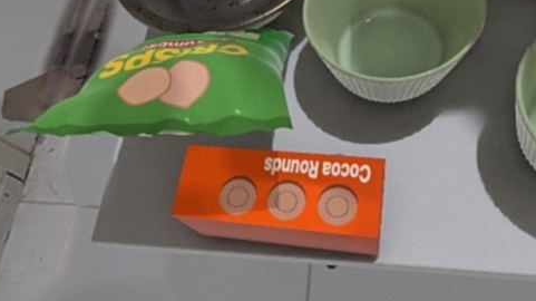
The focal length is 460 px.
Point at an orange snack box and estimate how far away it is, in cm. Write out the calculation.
Pixel: (257, 187)
Opposite edges: (177, 188), (382, 207)
Size in pixels = √((382 - 177)² + (207 - 188)²) = 206 px
Actual size ≈ 12.5 cm
Distance = focal length · actual size / size in pixels = 460 · 12.5 / 206 = 27.9 cm
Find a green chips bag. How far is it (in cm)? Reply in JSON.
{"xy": [175, 90], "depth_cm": 23.5}
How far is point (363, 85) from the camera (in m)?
0.300
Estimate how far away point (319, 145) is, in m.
0.341
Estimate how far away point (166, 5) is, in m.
0.406
